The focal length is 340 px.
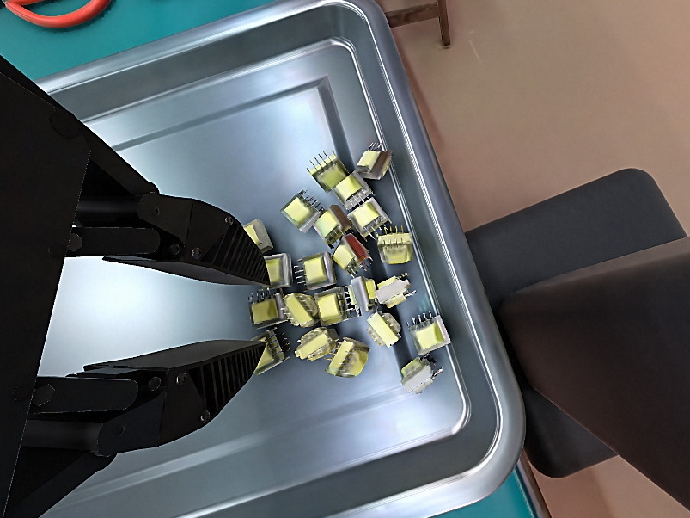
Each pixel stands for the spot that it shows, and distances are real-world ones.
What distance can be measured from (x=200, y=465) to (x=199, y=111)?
0.21 m

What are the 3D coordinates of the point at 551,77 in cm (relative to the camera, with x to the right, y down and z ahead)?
(60.9, -53.1, 86.5)

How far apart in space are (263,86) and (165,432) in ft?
0.65

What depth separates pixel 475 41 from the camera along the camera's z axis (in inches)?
37.19

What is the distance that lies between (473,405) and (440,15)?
1040 mm

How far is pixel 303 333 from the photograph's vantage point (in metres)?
0.20

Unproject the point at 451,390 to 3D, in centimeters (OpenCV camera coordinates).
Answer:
(5.8, 6.7, 17.4)

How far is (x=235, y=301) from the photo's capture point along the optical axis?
0.21m

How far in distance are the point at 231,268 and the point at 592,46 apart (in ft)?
3.99

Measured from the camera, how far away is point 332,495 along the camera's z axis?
17.4cm

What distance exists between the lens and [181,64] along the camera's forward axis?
236 millimetres

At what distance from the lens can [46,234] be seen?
7.4 cm

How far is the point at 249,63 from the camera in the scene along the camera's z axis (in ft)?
0.77

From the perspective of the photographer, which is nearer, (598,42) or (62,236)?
(62,236)

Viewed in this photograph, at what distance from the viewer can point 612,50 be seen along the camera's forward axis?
825 millimetres

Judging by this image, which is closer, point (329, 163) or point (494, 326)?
point (494, 326)

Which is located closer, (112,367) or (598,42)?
(112,367)
